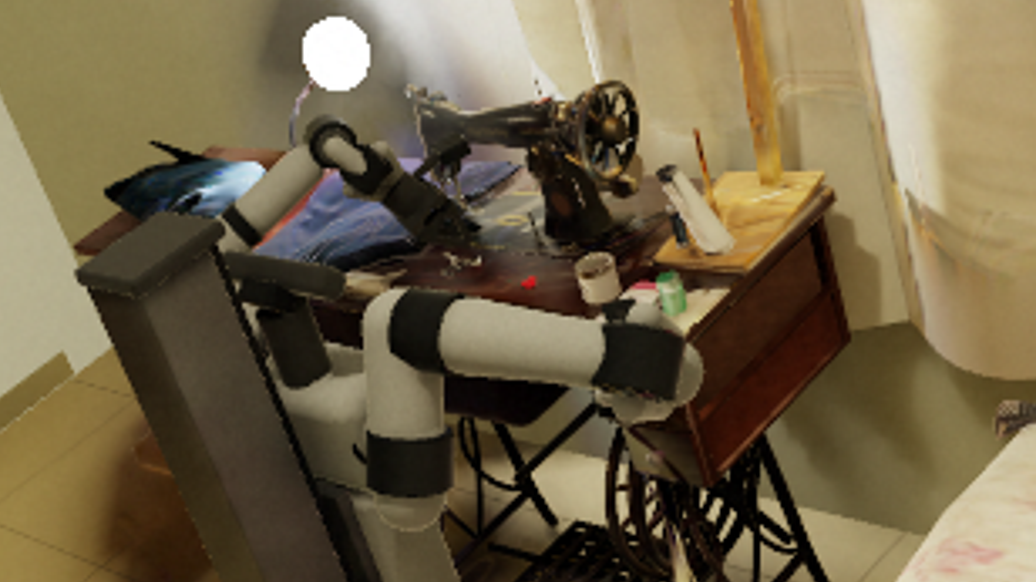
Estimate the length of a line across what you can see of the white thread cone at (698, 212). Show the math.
Actual size ≈ 14.2 cm
Edge pixels: (669, 165), (723, 253)
Size in the image = √((723 - 669)² + (253 - 165)²) = 103 px
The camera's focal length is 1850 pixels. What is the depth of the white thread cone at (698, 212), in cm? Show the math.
Distance = focal length × actual size / size in the image = 1850 × 14.2 / 103 = 255.0 cm
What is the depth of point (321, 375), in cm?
204.3
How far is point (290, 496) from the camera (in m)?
2.015
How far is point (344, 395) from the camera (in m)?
2.001
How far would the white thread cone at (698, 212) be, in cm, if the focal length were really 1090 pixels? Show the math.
Distance = focal length × actual size / size in the image = 1090 × 14.2 / 103 = 150.3 cm
